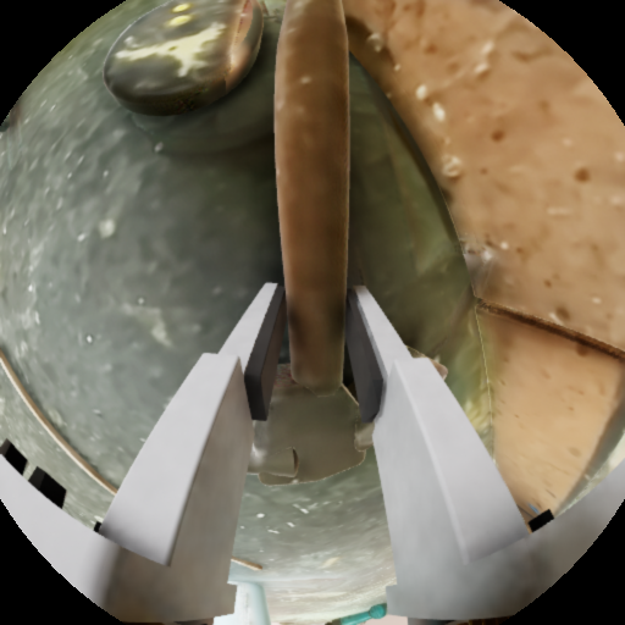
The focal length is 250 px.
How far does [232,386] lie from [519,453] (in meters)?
0.221

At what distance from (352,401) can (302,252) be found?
2.16 inches

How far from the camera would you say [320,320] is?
0.072 metres

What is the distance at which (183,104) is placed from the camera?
6.0 cm

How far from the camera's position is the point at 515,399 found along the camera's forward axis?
11.4cm

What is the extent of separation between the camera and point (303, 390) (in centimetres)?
8.1

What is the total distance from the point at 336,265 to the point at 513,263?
77mm

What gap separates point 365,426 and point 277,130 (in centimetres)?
10.3

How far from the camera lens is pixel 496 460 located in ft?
0.559

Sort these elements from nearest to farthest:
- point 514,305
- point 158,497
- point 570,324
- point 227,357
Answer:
point 158,497
point 227,357
point 570,324
point 514,305

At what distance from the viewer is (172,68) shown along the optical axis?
4.8 cm

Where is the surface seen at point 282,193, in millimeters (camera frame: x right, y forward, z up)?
(-8, 63, 33)

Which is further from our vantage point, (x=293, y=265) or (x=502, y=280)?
(x=502, y=280)

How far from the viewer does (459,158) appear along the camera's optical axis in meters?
0.074

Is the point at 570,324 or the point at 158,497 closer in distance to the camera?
the point at 158,497

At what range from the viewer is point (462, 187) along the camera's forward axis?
83 mm

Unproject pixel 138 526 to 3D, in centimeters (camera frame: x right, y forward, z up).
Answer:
(-1.6, 1.3, -1.9)
